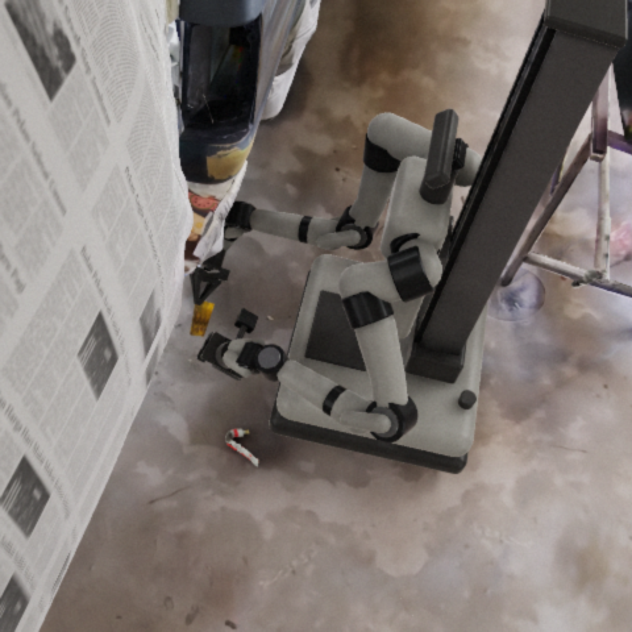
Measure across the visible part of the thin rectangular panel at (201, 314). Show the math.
Physical size ≈ 8.6 cm
Edges: (195, 335), (205, 301)
Size in pixels = √((205 − 195)² + (335 − 301)²) = 35 px
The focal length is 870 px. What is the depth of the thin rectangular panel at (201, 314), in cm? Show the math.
Distance = focal length × physical size ÷ size in pixels = 870 × 8.6 ÷ 35 = 213.8 cm
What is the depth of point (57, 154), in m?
0.855
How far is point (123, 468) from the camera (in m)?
2.017
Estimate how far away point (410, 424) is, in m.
1.686
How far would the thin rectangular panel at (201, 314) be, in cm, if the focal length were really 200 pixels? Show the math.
Distance = focal length × physical size ÷ size in pixels = 200 × 8.6 ÷ 35 = 49.1 cm
